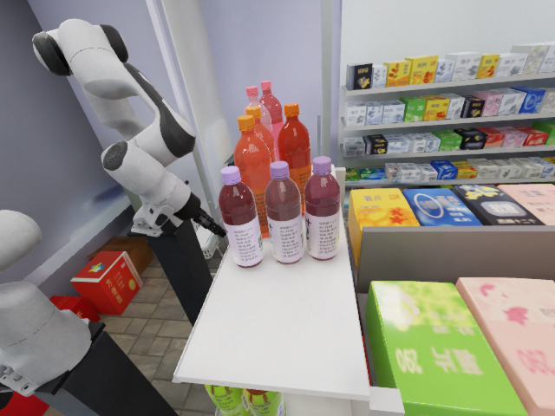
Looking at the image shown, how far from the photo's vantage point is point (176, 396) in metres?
1.649

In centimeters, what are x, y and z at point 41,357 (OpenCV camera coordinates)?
(-53.5, 33.9, 55.8)

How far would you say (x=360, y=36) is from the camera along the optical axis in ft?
5.979

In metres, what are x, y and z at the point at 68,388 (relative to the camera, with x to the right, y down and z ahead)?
(-0.498, 0.430, 0.586)

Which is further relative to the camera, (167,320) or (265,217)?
(167,320)

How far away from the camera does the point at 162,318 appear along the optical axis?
2.161 metres

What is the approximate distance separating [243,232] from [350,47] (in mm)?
2001

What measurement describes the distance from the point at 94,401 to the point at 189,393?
1.243m

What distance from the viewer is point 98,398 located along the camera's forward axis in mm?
665

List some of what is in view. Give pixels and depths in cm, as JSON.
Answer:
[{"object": "grape drink bottle", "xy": [244, 203], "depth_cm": 41.3}]

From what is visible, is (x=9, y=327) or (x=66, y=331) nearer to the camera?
(x=9, y=327)

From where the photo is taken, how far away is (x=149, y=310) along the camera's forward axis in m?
2.243

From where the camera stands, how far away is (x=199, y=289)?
4.045ft

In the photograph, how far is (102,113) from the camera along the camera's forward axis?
2.614ft

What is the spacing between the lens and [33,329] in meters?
0.534

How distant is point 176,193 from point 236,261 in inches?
8.91

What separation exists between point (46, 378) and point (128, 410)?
314mm

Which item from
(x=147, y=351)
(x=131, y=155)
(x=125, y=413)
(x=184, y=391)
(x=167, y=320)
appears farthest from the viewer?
(x=167, y=320)
